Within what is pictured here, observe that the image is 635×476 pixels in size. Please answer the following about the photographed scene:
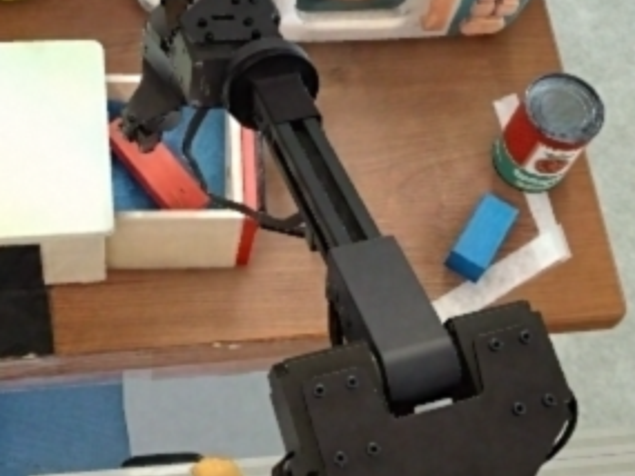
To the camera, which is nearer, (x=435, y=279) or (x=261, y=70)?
(x=261, y=70)

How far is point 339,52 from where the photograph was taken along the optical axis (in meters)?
0.89

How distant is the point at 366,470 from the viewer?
0.37m

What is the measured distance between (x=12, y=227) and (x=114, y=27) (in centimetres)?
25.4

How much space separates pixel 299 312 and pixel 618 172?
1017mm

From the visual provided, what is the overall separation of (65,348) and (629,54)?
128.6cm

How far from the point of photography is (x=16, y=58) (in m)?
0.73

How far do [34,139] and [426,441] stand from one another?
0.42 m

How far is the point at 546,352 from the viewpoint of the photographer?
397 millimetres

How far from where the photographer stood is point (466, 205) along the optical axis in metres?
0.85

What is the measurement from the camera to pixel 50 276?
0.76 m

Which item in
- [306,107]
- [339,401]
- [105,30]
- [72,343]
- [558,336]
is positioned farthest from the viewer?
[558,336]

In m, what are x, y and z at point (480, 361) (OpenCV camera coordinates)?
(0.058, 0.044, 0.388)

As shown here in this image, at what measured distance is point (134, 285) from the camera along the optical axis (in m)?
0.78

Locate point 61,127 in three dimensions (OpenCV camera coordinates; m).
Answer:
(-0.170, -0.073, 0.711)

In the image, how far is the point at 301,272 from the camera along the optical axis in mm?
805

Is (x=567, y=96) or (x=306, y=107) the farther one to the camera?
(x=567, y=96)
